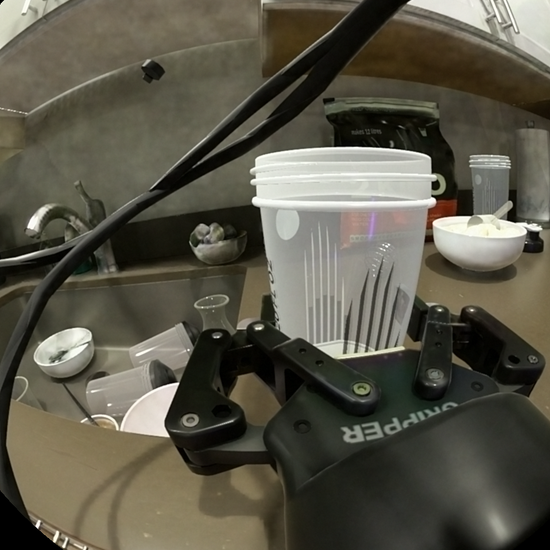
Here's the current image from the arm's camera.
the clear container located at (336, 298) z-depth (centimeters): 10.1
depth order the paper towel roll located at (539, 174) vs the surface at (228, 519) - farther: paper towel roll located at (539, 174)
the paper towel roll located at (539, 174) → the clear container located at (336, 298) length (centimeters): 85.8
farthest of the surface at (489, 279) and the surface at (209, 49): surface at (209, 49)
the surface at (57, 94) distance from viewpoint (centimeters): 46.0
